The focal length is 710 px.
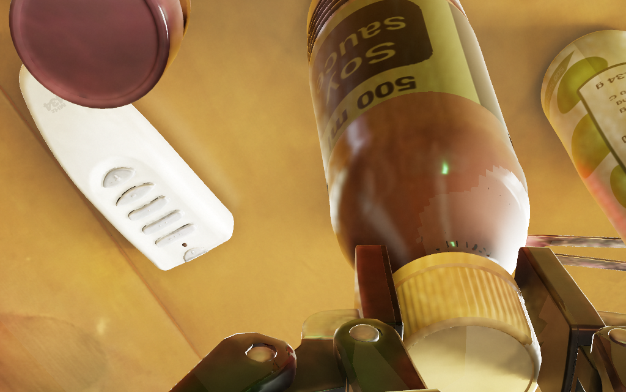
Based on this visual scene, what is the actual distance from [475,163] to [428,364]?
0.175ft

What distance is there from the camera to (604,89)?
0.292 m

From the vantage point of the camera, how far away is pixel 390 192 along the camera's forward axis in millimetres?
174

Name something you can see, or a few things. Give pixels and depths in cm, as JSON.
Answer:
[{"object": "white remote control", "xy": [110, 173], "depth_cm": 34.8}]

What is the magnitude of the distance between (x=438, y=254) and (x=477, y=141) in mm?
38

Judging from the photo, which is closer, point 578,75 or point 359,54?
point 359,54

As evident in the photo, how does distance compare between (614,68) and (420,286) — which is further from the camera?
(614,68)

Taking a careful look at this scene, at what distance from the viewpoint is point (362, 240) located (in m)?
0.179

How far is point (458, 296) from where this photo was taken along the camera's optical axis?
146 millimetres

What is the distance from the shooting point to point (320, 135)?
9.04 inches

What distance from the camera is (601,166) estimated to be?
272 mm

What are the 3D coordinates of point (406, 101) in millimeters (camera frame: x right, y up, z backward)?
(26, 26, -194)

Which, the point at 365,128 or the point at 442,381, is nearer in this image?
the point at 442,381

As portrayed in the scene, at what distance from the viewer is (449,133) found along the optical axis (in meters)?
0.181

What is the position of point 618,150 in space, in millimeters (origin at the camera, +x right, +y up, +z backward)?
(114, 17, -265)

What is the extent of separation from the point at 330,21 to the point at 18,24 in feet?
0.353

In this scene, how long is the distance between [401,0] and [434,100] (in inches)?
2.66

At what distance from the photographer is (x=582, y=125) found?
0.293 meters
